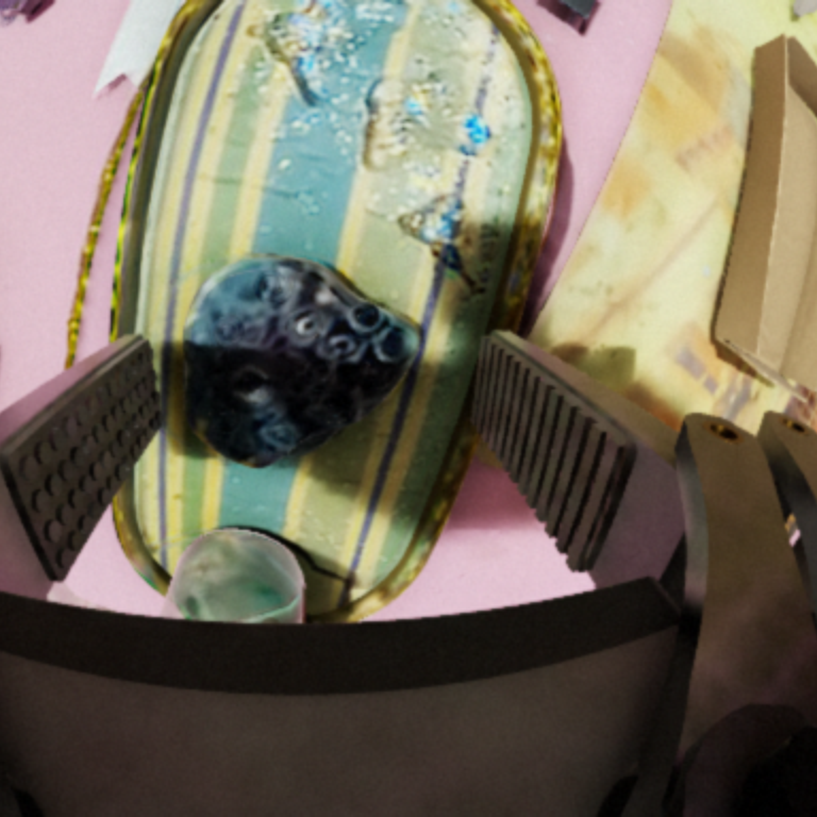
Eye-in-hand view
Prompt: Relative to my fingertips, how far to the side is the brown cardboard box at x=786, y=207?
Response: right 19.5 cm

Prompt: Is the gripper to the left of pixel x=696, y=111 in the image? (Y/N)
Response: Y

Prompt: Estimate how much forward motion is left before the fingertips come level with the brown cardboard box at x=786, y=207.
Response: 1.5 cm

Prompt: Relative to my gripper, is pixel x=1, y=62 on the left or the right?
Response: left

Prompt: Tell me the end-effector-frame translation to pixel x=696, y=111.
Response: right 13.5 cm, then up 9.4 cm, then forward 2.0 cm

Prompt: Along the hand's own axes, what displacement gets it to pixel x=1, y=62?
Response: left 10.4 cm, then up 10.6 cm, then forward 2.1 cm

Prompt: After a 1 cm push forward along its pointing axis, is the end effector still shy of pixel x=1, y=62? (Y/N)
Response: Y

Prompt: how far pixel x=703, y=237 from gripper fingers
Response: 14.8 cm

